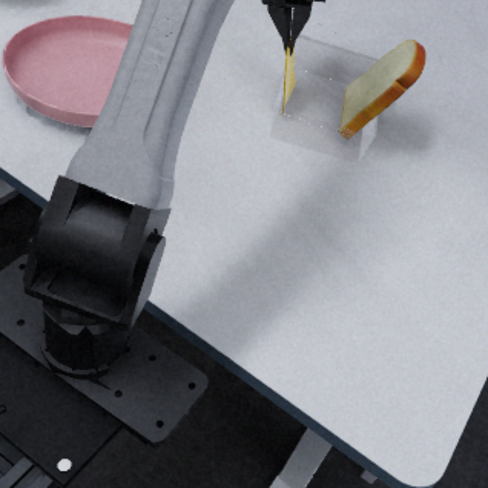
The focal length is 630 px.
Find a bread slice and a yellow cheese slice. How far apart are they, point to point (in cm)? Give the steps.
Bread slice: pixel (364, 98), depth ≈ 82.0 cm
Yellow cheese slice: pixel (292, 82), depth ≈ 88.2 cm
Difference in the image plane ≈ 10.0 cm
Depth difference = 88.2 - 82.0 = 6.2 cm
Distance = √(difference in the image plane² + depth difference²) = √(10.0² + 6.2²) = 11.8 cm
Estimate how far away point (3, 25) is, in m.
0.837
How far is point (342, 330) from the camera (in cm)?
63.2
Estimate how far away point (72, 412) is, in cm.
47.7
